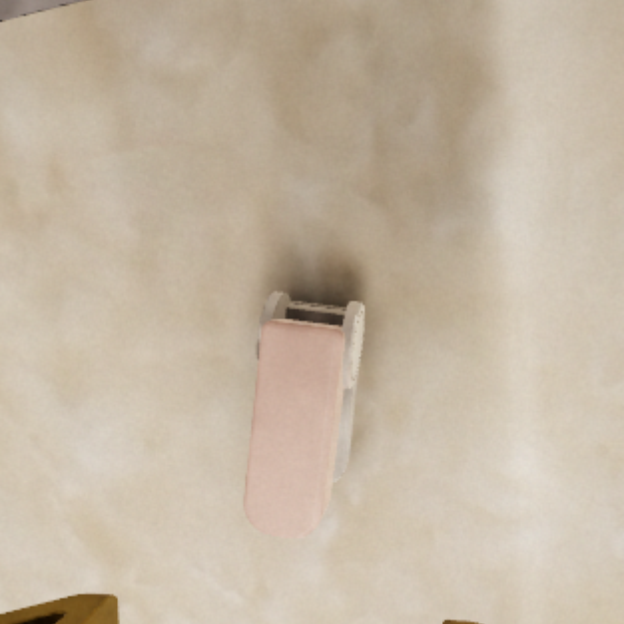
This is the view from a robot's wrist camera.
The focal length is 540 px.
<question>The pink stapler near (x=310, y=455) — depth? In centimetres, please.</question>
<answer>I'd say 15.0 centimetres.</answer>
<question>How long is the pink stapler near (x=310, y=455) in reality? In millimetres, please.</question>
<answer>About 70 millimetres.</answer>
